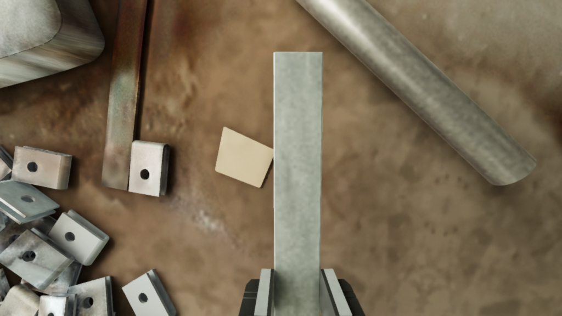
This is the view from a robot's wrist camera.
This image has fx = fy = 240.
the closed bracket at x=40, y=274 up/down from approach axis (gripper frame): Down 2.8cm
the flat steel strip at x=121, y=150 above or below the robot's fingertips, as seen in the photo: Above
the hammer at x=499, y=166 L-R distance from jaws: Right 12.4cm
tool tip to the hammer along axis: 2.7cm
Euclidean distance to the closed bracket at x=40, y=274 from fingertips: 21.2cm
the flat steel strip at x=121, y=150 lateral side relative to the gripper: Left
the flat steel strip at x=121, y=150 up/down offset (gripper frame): Up 7.0cm
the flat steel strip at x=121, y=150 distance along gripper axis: 8.3cm
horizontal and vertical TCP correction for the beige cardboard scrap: Left 4.5cm, up 6.9cm
